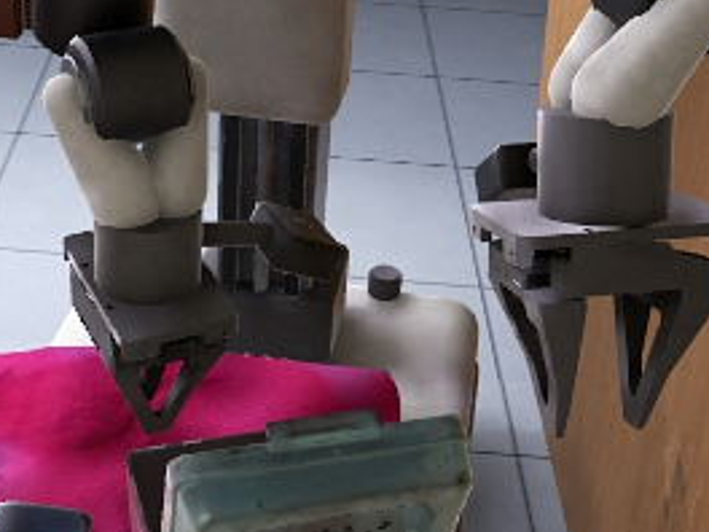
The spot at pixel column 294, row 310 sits 1.4 m from the camera.
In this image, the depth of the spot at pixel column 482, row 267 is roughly 2.0 m.
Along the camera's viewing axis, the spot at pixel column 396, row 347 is 1.5 m out.
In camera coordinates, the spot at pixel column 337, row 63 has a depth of 1.1 m.
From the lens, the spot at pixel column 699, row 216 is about 0.6 m away.
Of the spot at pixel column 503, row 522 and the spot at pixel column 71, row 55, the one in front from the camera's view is the spot at pixel column 71, row 55.
